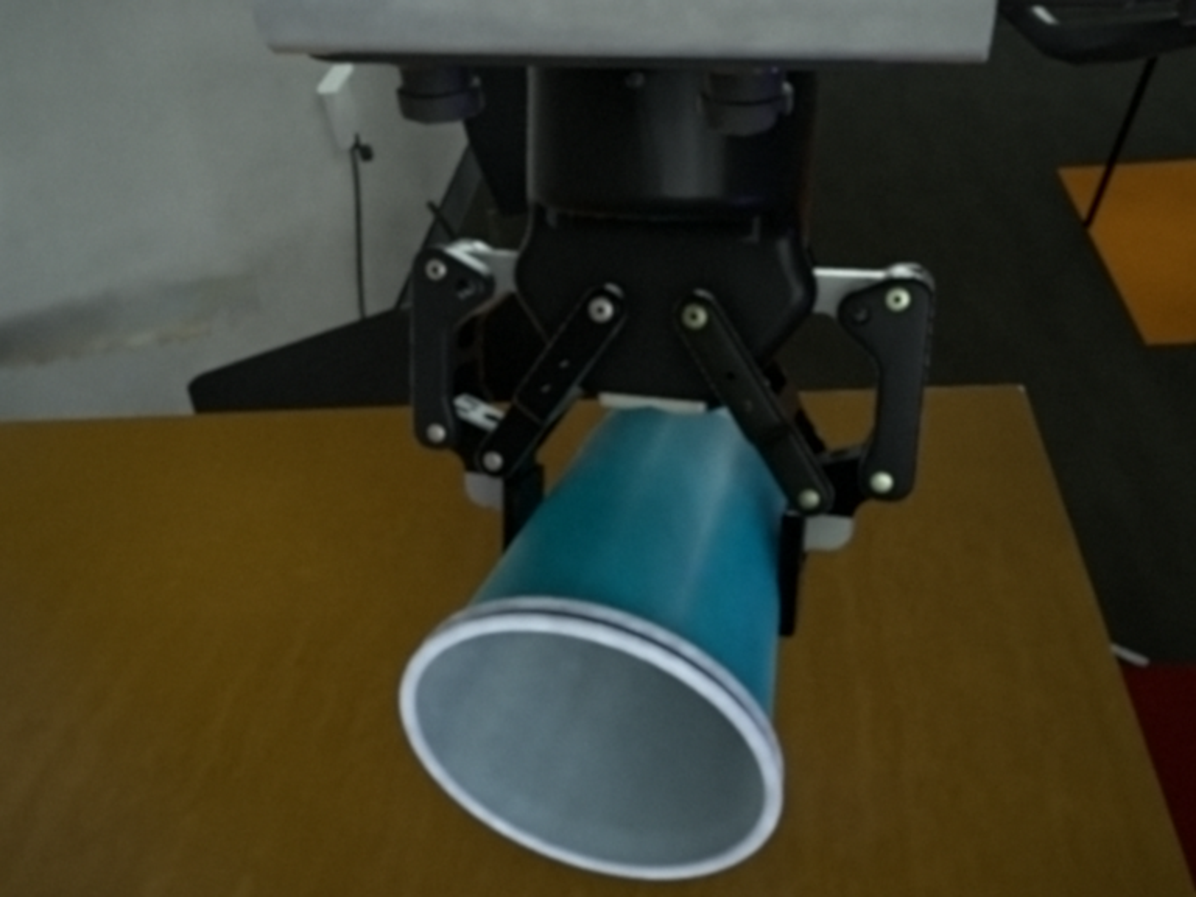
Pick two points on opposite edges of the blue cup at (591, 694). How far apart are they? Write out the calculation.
True span ≈ 12.6 cm
Edge pixels: (590, 868), (595, 426)
Span in pixels = √((595 − 590)² + (868 − 426)²) = 442 px
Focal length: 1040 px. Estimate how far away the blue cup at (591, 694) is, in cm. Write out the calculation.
Distance = focal length × true span ÷ span in pixels = 1040 × 12.6 ÷ 442 = 29.6 cm
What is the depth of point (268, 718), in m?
0.386
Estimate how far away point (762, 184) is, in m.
0.248
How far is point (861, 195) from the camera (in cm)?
212.6
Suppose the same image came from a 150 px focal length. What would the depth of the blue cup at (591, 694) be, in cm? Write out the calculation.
Distance = focal length × true span ÷ span in pixels = 150 × 12.6 ÷ 442 = 4.3 cm
